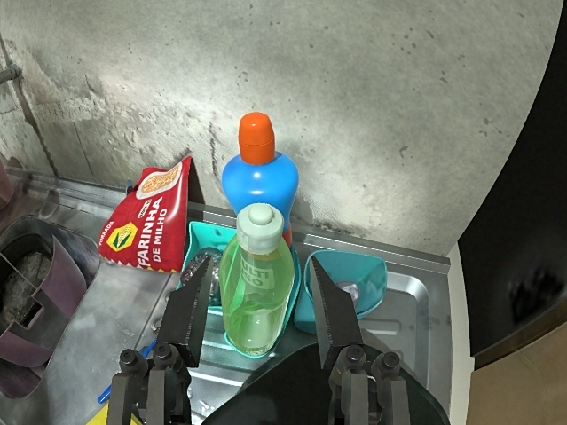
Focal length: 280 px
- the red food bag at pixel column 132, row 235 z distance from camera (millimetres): 381
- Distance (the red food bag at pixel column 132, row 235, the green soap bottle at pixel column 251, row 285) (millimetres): 292
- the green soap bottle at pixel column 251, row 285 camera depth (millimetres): 178
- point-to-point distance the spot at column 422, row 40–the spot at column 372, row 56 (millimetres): 58
